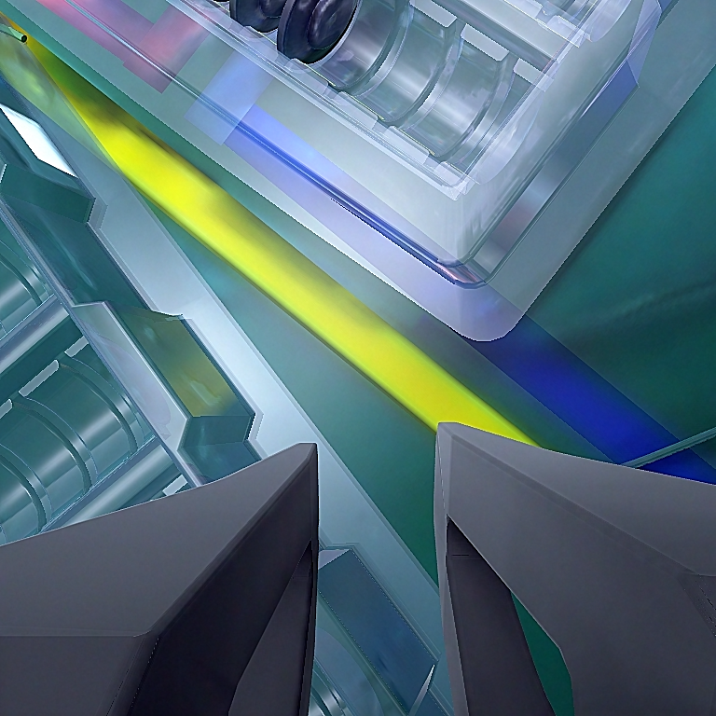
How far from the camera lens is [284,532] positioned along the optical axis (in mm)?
73

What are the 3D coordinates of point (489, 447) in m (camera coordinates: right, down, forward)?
(0.012, 0.008, 0.078)

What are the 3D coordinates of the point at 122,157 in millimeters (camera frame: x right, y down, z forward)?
(-85, -72, 300)

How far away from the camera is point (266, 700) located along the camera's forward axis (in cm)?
8.7

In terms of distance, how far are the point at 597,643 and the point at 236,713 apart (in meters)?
0.05

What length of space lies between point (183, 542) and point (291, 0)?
229mm

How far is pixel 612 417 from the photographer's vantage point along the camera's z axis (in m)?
0.26

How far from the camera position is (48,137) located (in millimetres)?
288

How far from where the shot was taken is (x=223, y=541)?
2.03 inches

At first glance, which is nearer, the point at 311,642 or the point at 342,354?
the point at 311,642

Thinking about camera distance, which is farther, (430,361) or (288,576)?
(430,361)

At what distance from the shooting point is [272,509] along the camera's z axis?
0.07 m

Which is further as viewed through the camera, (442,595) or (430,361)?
(430,361)

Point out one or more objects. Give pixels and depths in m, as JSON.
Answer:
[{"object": "cord", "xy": [637, 461], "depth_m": 0.247}]

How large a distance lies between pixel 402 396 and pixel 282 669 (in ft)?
0.61

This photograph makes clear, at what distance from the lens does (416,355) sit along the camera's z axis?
0.892 feet

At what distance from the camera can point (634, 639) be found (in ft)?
0.13
